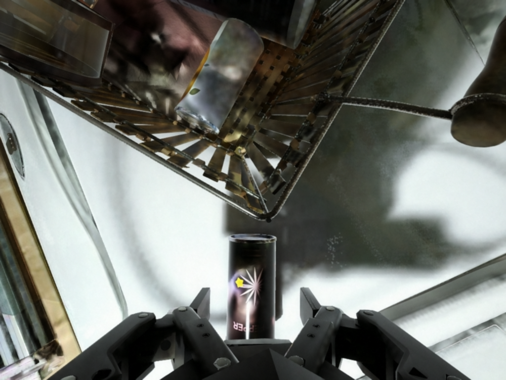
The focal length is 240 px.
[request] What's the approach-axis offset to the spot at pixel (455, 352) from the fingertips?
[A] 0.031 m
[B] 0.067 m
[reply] [A]
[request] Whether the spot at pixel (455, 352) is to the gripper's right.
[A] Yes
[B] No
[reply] [A]
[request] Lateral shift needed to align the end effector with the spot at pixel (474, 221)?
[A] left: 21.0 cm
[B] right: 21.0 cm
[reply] [B]
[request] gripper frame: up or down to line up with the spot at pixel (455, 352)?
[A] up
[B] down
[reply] [B]
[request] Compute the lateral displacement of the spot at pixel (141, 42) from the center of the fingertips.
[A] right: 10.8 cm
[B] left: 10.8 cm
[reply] [B]
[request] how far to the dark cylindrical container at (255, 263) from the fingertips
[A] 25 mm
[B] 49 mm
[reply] [A]
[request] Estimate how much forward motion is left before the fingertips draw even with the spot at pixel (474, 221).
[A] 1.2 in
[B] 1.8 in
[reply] [B]
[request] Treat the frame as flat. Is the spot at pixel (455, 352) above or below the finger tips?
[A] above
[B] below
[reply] [B]
